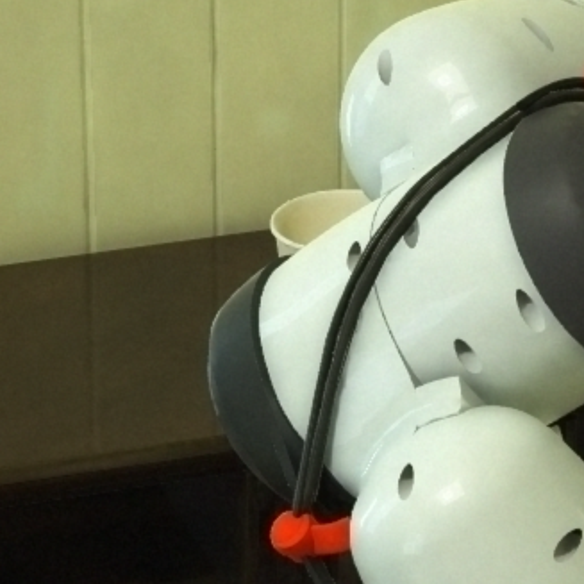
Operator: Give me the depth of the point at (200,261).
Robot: The depth is 2.49 metres.
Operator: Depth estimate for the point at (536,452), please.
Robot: Depth: 1.53 metres.
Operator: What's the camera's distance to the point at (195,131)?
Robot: It's 2.51 metres away.
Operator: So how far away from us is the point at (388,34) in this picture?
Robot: I'd say 1.66 metres.
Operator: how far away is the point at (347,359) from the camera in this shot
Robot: The point at (347,359) sits about 1.58 metres away.
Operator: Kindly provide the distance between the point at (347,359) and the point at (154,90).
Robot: Somewhere around 0.93 metres.
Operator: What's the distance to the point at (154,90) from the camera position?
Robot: The camera is 2.49 metres from the point at (154,90).
